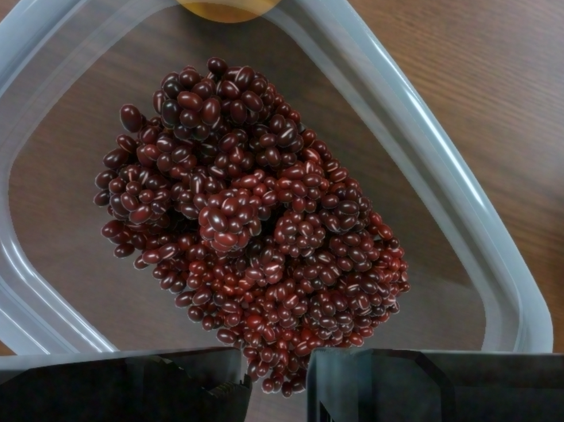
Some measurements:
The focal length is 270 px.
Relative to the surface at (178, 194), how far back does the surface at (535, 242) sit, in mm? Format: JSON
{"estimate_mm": 44}
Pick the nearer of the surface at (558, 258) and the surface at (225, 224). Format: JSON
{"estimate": "surface at (225, 224)"}
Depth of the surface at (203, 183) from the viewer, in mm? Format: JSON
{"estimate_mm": 100}
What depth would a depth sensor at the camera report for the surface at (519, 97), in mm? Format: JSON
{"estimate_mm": 126}
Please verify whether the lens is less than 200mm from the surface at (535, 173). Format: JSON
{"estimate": true}
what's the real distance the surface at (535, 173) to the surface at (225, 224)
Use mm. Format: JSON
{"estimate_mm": 156}
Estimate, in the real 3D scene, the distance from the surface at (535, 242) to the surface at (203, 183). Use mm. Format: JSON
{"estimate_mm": 174}
